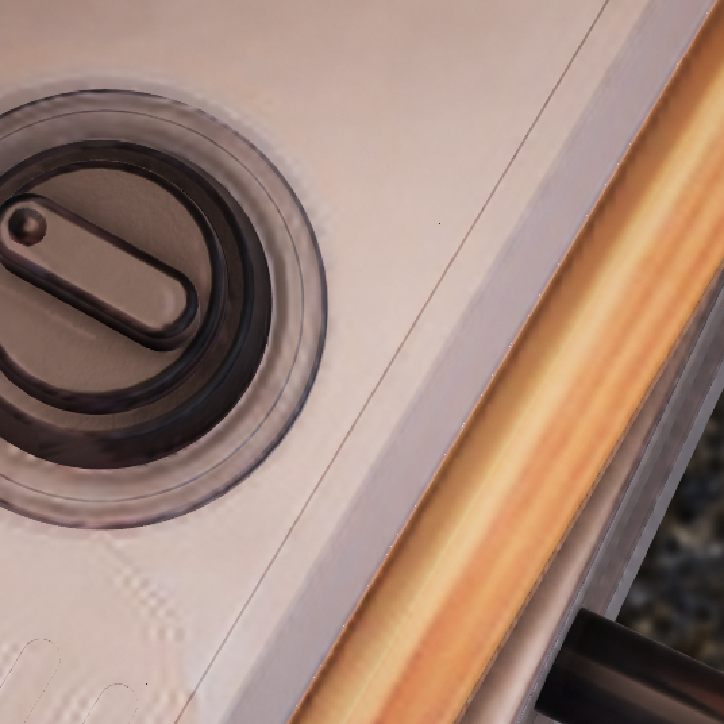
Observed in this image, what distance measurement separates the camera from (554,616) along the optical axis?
1.757ft

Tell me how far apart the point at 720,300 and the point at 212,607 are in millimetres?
91

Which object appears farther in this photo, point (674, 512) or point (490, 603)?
point (674, 512)

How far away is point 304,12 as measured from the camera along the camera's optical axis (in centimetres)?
52.1

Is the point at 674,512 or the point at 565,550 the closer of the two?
the point at 565,550

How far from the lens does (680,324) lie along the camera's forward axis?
1.726 feet

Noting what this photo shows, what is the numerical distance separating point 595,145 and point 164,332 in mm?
59

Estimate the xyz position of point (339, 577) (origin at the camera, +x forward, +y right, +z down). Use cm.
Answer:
(51.1, -0.2, 2.3)

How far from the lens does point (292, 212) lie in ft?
1.686

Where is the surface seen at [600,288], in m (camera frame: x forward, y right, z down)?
(0.527, 0.027, -0.008)

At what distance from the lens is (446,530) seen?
52.1cm

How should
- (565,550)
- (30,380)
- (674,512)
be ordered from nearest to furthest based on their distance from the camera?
1. (30,380)
2. (565,550)
3. (674,512)

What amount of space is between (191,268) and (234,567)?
3.4 cm

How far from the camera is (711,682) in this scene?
0.575 metres

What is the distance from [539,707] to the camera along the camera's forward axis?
57.7 centimetres

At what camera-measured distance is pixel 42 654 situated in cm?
50.6

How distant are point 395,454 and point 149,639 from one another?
0.034 meters
